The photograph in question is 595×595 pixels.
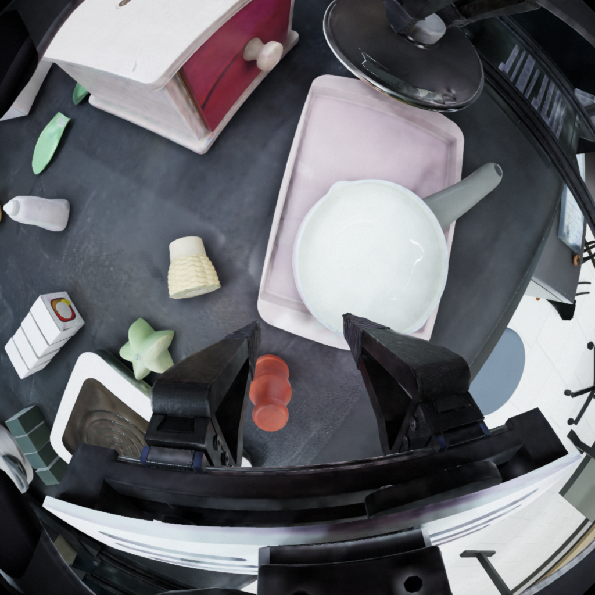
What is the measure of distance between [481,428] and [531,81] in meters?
0.449

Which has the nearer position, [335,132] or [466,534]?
[466,534]

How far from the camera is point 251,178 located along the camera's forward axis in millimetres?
206

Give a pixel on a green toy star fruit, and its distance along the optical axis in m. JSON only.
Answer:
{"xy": [142, 352], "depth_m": 0.189}

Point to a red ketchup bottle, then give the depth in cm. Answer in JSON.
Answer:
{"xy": [269, 413], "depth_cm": 15.3}

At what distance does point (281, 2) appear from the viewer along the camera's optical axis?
117 millimetres

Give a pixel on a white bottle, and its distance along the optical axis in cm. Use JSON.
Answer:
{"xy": [46, 211], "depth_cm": 16.1}

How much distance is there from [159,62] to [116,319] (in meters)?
0.200

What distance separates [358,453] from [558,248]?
0.742 meters

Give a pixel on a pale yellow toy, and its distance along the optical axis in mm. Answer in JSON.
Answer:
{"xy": [190, 269], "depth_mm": 179}

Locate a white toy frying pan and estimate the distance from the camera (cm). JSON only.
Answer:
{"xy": [352, 267], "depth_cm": 21.7}

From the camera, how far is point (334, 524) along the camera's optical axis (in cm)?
3.6

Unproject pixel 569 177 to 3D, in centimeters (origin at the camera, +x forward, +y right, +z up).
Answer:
(22.1, 35.1, 15.5)

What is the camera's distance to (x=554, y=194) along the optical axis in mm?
230

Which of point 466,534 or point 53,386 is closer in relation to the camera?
point 466,534

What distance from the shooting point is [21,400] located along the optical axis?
0.693 feet

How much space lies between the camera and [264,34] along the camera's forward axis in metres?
0.138

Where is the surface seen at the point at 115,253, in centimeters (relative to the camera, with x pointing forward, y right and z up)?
(20.4, -15.4, 3.7)

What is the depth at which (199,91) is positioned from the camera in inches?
5.15

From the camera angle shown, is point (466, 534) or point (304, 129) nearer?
point (466, 534)

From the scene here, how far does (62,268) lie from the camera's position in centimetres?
20.0

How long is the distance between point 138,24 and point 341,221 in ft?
0.639
